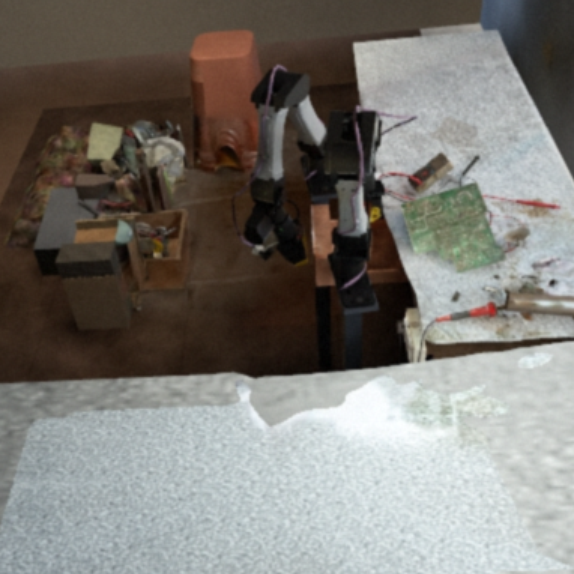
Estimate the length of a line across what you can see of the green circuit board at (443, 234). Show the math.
Real size ≈ 18.2 cm
Endpoints: (411, 244), (488, 222)
Size in pixels = sqrt((488 - 411)^2 + (244 - 222)^2) = 80 px
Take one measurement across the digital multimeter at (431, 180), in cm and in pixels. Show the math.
Real size ≈ 10.9 cm
Endpoints: (417, 192), (452, 165)
Size in pixels = sqrt((452 - 417)^2 + (192 - 165)^2) = 44 px
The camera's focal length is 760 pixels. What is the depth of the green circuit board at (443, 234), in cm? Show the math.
Distance = focal length * real size / size in pixels = 760 * 18.2 / 80 = 172.9 cm
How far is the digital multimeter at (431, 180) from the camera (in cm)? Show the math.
Distance = focal length * real size / size in pixels = 760 * 10.9 / 44 = 188.3 cm
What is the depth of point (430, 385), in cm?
156.6
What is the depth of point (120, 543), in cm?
140.2
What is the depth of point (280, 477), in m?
1.458
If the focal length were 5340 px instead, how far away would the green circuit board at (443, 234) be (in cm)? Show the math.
Distance = focal length * real size / size in pixels = 5340 * 18.2 / 80 = 1214.8 cm
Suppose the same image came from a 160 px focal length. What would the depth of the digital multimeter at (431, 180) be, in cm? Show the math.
Distance = focal length * real size / size in pixels = 160 * 10.9 / 44 = 39.6 cm
